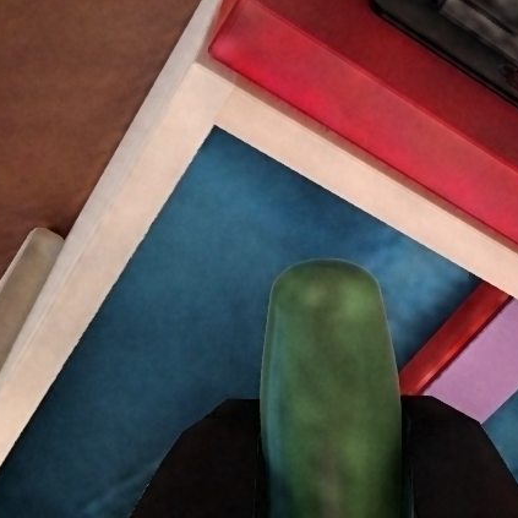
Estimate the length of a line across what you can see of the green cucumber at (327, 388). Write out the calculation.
Real size ≈ 1.8 cm
Opposite edges: (261, 388), (399, 388)
Size in pixels = 399 − 261 = 138 px
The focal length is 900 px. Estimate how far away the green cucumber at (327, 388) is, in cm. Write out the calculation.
Depth = focal length × real size / size in pixels = 900 × 1.8 / 138 = 11.7 cm
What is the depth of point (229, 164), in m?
0.155
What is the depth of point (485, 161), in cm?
10.5
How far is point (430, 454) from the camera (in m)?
0.120
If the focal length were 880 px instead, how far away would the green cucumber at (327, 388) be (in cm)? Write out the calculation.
Depth = focal length × real size / size in pixels = 880 × 1.8 / 138 = 11.5 cm
